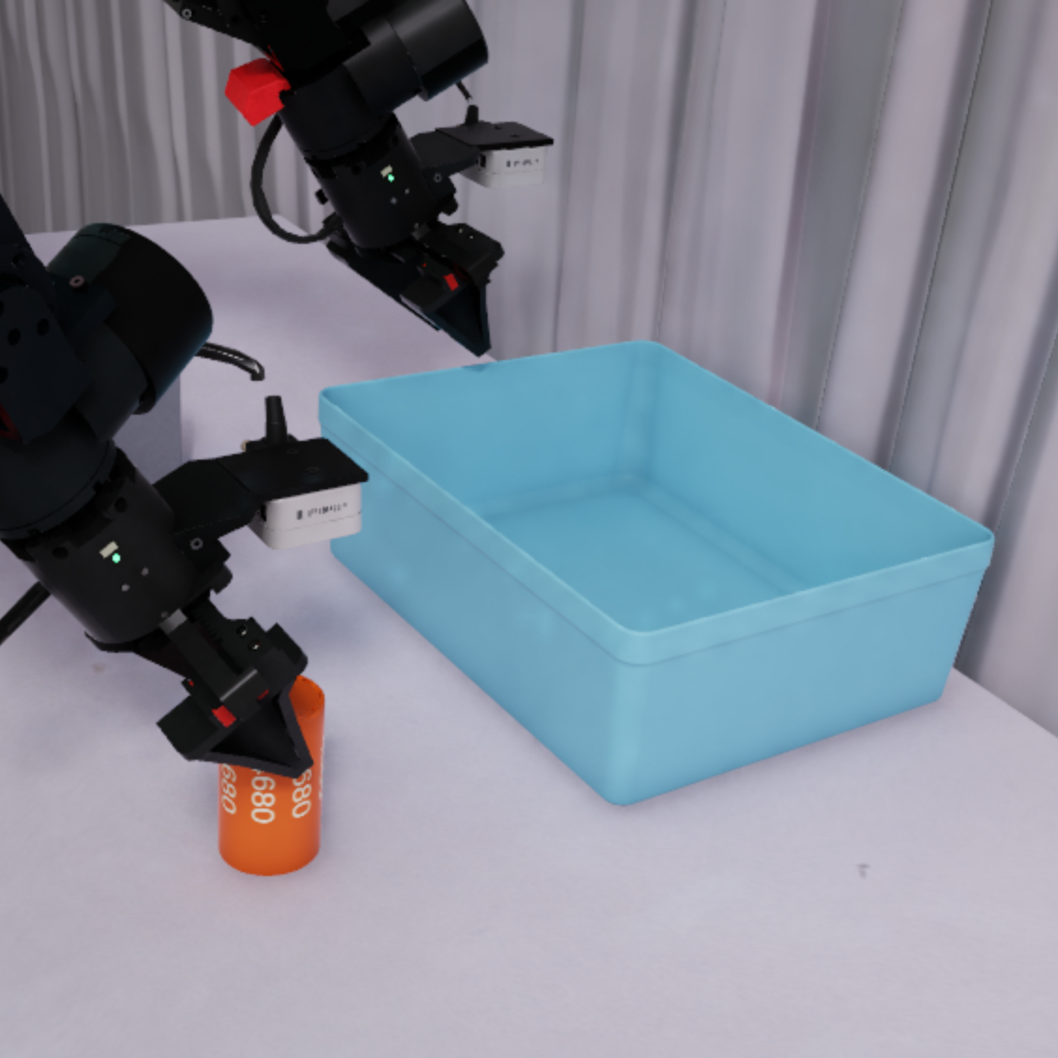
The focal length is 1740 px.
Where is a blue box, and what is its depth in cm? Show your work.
Position in the image: (725, 608)
Edge pixels: (319, 395), (889, 716)
Size in the image = √((889 - 319)² + (716 - 395)²) = 654 px
Physical size ≈ 38.6 cm
Depth = focal length · physical size / size in the image = 1740 · 38.6 / 654 = 102.7 cm
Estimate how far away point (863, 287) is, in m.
1.039
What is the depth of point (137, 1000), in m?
0.709
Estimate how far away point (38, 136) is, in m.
2.274
